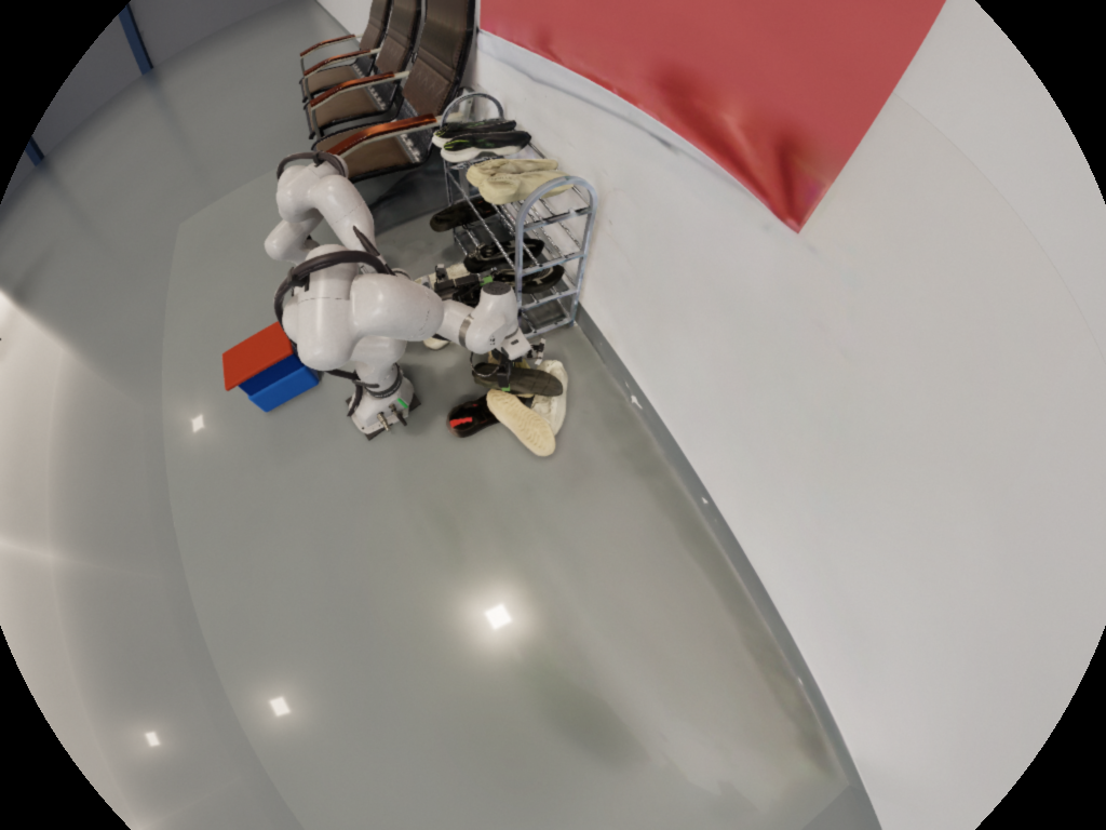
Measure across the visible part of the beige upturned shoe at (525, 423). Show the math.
True size ≈ 26.0 cm
Opposite edges: (490, 389), (553, 450)
Size in the image = √((553 − 490)² + (450 − 389)²) = 88 px
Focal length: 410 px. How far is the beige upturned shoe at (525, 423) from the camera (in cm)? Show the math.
Distance from the camera = focal length × true size / size in the image = 410 × 26.0 / 88 = 121.1 cm
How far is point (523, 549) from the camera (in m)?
1.09
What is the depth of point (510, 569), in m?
1.07
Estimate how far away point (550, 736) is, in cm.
88.2
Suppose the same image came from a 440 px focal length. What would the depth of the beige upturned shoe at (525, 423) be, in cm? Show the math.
Distance from the camera = focal length × true size / size in the image = 440 × 26.0 / 88 = 130.0 cm
